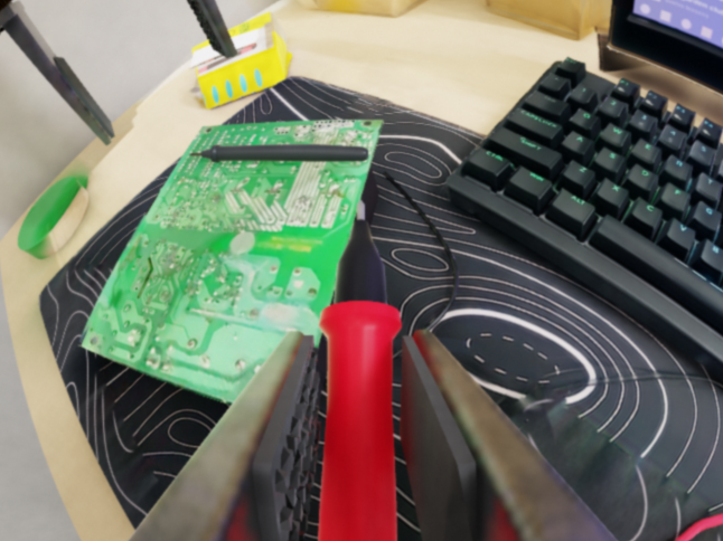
What is the Euclidean distance between the red probe at (372, 494) and the keyboard at (638, 198)? ~17.1 centimeters
So how far is the black cord at (438, 319) from the green disc at (45, 240)? ~33.3 centimeters
how far away is the yellow carton at (259, 70) from the camera in this shot ~30.8 centimeters
Of the spot at pixel (346, 219) and the red probe at (372, 494), which one is farther from the camera? The spot at pixel (346, 219)
Looking at this photo, is the green disc at (45, 240) or the keyboard at (638, 198) farther from where the picture was taken? The green disc
